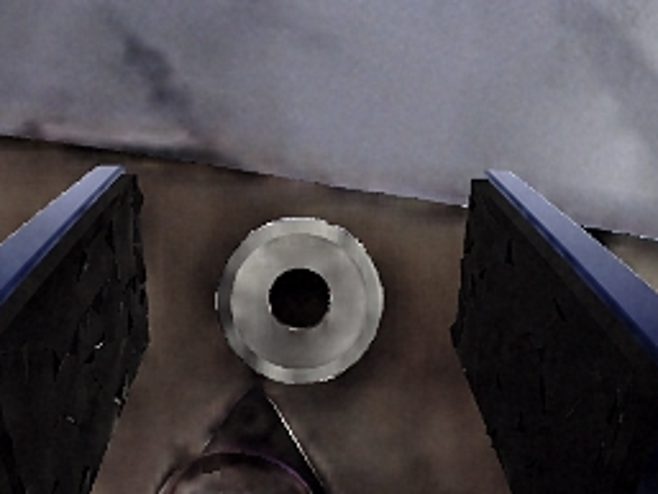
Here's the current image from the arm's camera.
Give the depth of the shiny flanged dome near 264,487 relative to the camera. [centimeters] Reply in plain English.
Seen from the camera, the shiny flanged dome near 264,487 lies at a depth of 10.5 cm.
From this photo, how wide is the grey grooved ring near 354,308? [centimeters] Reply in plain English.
Measured across, the grey grooved ring near 354,308 comes to 2.5 cm.
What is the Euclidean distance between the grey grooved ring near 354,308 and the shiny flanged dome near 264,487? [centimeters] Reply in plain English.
Straight-line distance, the grey grooved ring near 354,308 to the shiny flanged dome near 264,487: 3.2 cm.
